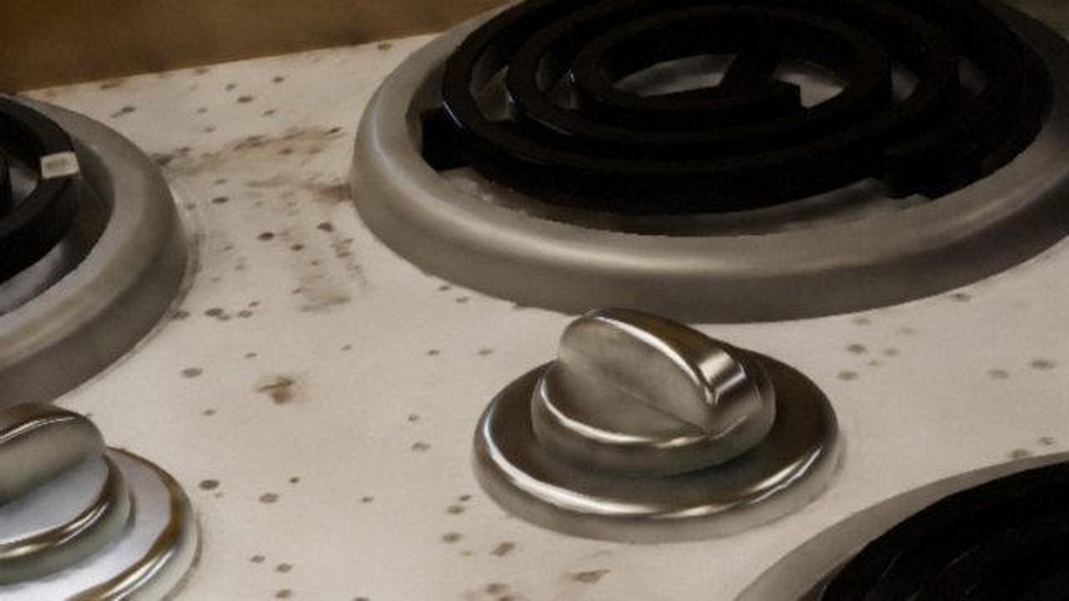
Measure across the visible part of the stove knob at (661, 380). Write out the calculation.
True size ≈ 2.4 cm
Opposite edges: (630, 475), (681, 324)
Size in the image = √((681 − 630)² + (475 − 324)²) = 159 px
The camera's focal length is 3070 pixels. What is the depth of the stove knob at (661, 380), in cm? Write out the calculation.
Distance from the camera = focal length × true size ÷ size in the image = 3070 × 2.4 ÷ 159 = 46.3 cm
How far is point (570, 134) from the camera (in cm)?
51.9
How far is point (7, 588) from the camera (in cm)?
41.8
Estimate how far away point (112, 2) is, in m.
0.591
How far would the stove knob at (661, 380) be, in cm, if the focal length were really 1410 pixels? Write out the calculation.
Distance from the camera = focal length × true size ÷ size in the image = 1410 × 2.4 ÷ 159 = 21.3 cm
